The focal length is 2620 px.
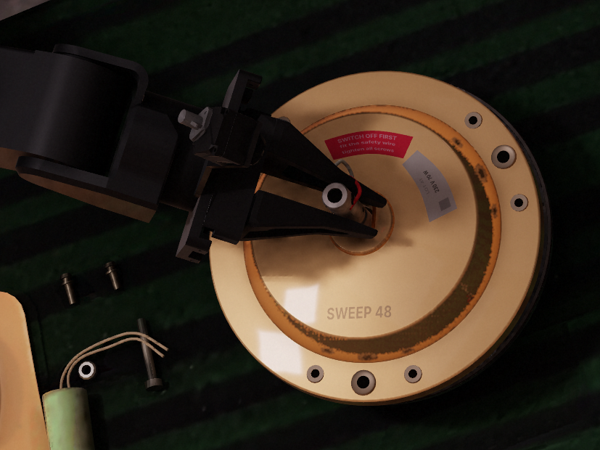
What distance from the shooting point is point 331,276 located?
1.49 m

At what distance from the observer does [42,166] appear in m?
1.42

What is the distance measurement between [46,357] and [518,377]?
29.9cm

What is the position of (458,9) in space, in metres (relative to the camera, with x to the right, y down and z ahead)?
(0.097, -0.133, 1.607)

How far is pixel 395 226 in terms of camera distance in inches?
58.34

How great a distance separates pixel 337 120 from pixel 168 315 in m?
0.18

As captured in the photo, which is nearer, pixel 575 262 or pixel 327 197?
pixel 327 197

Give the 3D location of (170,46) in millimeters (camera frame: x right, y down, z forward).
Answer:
(-82, -113, 1655)

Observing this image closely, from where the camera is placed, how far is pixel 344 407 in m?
1.56

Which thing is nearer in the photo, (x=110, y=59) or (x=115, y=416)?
(x=110, y=59)

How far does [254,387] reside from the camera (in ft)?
5.20

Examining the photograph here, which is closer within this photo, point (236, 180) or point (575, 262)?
point (236, 180)

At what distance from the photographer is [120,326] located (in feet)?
5.31

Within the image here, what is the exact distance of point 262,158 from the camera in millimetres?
1424

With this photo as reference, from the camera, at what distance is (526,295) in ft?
4.85

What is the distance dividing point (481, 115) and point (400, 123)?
0.05 meters

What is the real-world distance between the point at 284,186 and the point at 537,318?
0.565ft

